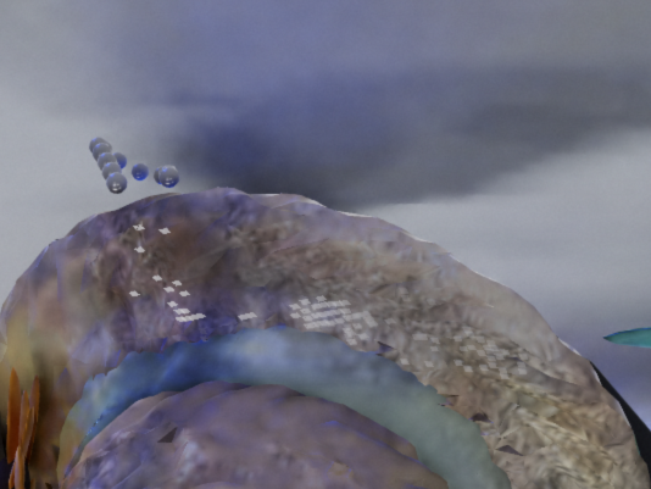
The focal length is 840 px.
Estimate the camera's range to the spot at pixel x=46, y=359. I need it in centimetres. The camera is 9 centimeters from the spot at pixel x=46, y=359.
For this image, is the spot at pixel x=296, y=279 less than 20 centimeters away from the camera? Answer yes or no. Yes
does the spot at pixel x=17, y=316 exceed 5.9 centimeters in distance from the camera
Answer yes or no. Yes
What distance separates the spot at pixel x=139, y=332 from the camera? I need it in centimetres. It's about 8 centimeters away.
How far is the spot at pixel x=17, y=316 from the spot at pixel x=572, y=472? I need it in centimetres. They're about 6 centimeters apart.
The spot at pixel x=572, y=472 or the spot at pixel x=604, y=240: which one is farther away from the camera? That's the spot at pixel x=604, y=240.
If I'm looking through this camera, how far away is the spot at pixel x=340, y=379? I need it in centimetres. 8 centimeters or so.
I'm wondering how far the spot at pixel x=340, y=379 is from the spot at pixel x=604, y=240. I need it in centimetres. They're about 9 centimeters apart.
